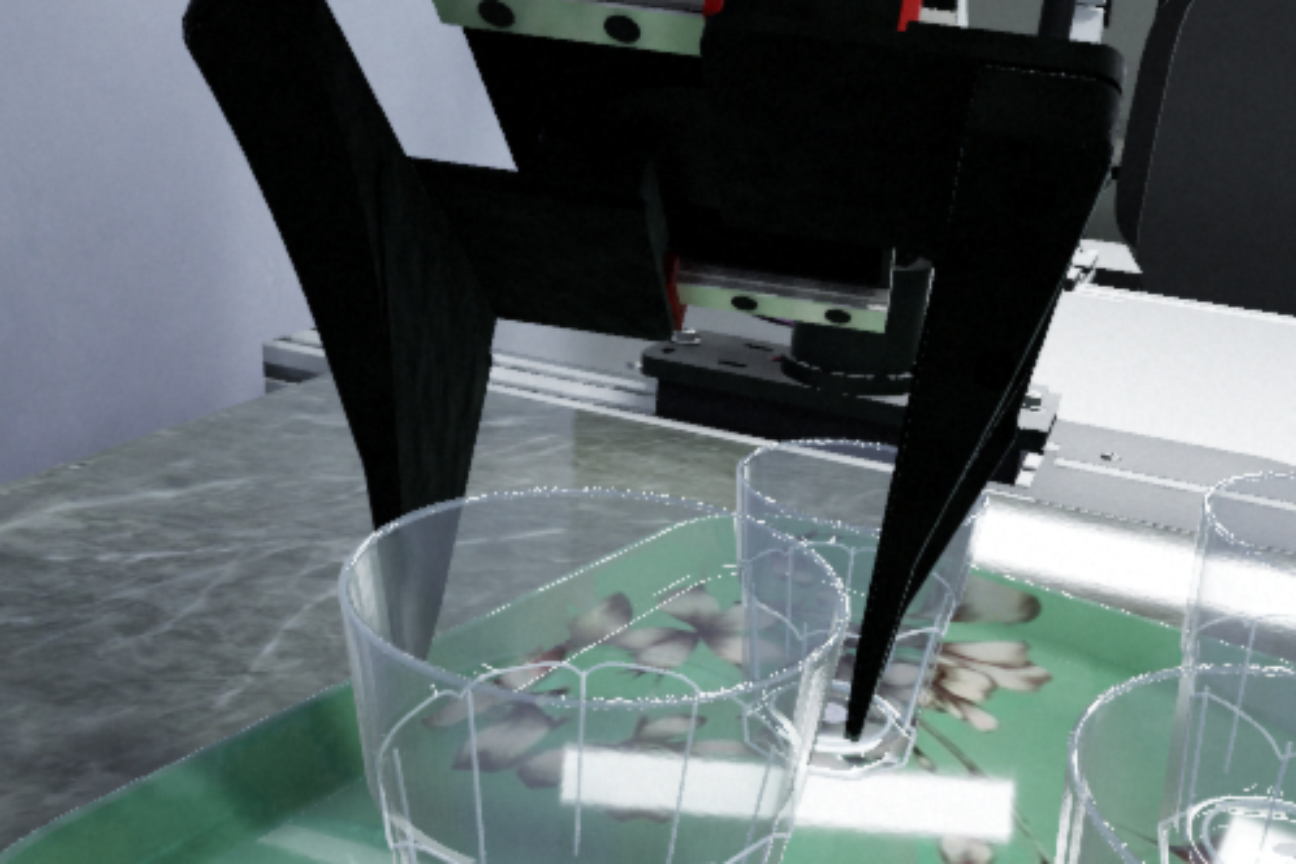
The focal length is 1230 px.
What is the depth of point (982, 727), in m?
0.355
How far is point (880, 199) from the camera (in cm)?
20.6
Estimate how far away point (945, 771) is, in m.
0.331
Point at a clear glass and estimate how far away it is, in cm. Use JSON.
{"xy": [508, 641], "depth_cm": 24.3}
